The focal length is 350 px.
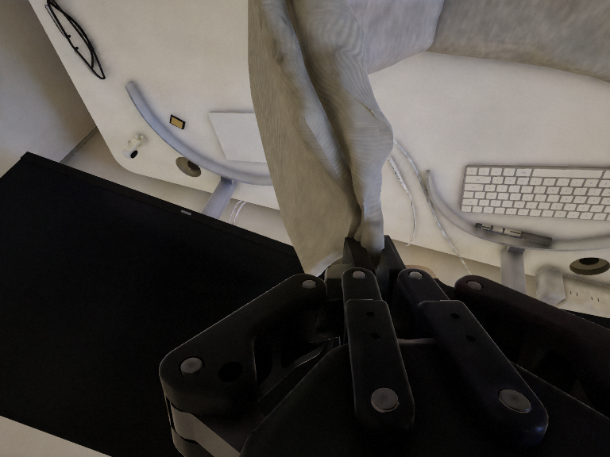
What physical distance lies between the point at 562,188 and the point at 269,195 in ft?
1.882

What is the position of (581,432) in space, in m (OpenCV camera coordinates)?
(0.056, 0.041, 0.071)

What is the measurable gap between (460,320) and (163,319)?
50.5 cm

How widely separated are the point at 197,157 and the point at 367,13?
0.532 meters

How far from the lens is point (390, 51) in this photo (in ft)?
1.351

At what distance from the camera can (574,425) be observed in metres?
0.072

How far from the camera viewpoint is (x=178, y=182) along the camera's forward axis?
0.907 meters

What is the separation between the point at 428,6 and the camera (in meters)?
0.398

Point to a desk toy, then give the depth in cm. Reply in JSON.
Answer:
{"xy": [130, 148], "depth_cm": 77.5}

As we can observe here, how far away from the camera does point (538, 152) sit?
0.554m

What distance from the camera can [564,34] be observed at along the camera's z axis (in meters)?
0.398

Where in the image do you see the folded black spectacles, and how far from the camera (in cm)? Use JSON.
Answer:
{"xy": [79, 56], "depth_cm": 64.7}

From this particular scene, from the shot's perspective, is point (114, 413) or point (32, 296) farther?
point (32, 296)

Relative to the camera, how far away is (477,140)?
56.9 centimetres

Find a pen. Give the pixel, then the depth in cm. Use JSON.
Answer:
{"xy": [521, 234], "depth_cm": 68.6}

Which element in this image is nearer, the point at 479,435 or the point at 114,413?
the point at 479,435

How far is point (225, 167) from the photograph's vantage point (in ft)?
2.640

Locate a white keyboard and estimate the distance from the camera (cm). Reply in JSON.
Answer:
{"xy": [492, 182], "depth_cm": 61.5}

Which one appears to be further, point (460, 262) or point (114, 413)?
point (460, 262)

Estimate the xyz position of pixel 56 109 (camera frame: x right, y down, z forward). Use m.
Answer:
(-0.655, -0.315, 0.925)

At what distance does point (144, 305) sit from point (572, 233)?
762 millimetres
